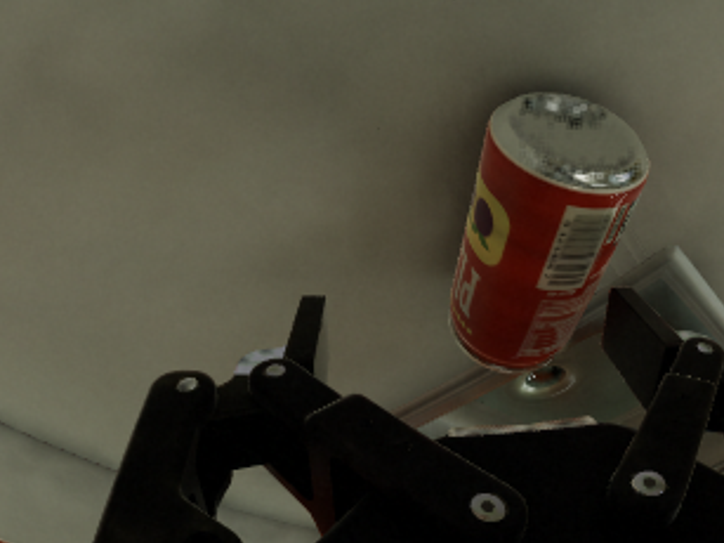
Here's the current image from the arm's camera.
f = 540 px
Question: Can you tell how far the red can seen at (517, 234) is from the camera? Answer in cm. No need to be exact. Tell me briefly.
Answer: 17 centimeters, roughly.

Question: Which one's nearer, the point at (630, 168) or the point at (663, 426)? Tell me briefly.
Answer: Closer: the point at (663, 426)

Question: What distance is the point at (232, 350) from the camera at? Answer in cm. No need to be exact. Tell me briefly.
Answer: 30 centimeters, roughly.

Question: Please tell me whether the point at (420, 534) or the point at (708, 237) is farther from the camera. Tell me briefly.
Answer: the point at (708, 237)

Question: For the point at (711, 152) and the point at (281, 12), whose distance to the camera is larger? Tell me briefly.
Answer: The point at (711, 152) sits farther back.

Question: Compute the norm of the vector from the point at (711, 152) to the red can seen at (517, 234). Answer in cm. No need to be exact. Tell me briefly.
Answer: Around 12 centimeters.

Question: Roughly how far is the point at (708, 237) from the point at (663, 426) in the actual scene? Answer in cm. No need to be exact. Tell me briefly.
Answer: ~21 centimeters

